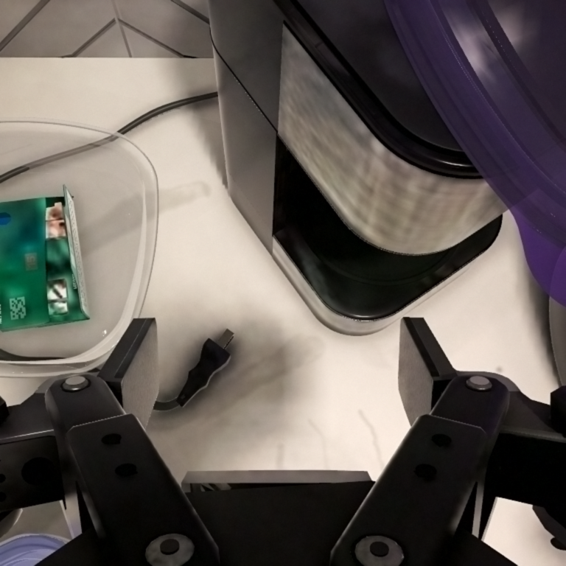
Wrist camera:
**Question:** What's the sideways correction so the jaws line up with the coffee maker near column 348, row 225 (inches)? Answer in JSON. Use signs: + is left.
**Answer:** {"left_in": -1.2}

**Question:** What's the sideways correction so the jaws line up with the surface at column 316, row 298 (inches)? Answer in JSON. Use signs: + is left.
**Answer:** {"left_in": -0.9}

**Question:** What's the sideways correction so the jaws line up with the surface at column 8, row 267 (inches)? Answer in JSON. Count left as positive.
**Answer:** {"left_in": 7.2}

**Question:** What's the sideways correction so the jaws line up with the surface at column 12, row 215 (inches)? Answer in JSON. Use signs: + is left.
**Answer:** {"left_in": 7.3}

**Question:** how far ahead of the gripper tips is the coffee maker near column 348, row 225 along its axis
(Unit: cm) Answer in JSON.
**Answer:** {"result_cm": 10.9}

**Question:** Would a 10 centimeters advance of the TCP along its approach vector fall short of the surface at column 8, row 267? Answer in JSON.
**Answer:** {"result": true}

